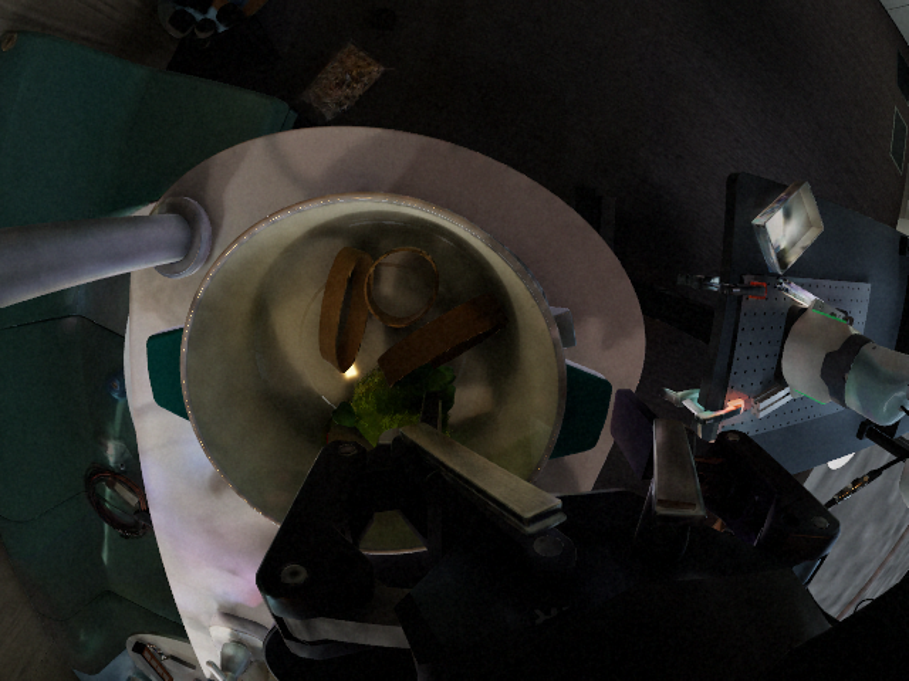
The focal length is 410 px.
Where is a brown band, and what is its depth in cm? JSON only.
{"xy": [459, 328], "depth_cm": 14.6}
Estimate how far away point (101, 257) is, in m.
0.108
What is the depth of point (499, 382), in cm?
17.9
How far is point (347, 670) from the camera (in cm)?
20.5
